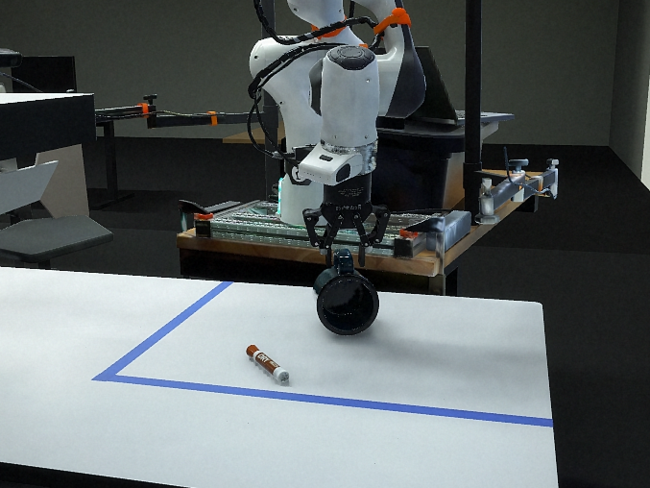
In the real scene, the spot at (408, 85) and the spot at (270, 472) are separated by 0.63 meters, point to point.
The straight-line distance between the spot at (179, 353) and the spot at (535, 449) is 0.57 meters.
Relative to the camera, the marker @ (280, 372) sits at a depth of 1.13 meters.
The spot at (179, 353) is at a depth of 1.25 meters.
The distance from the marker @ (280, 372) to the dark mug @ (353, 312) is 0.29 meters.
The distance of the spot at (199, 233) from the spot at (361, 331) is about 0.59 meters.
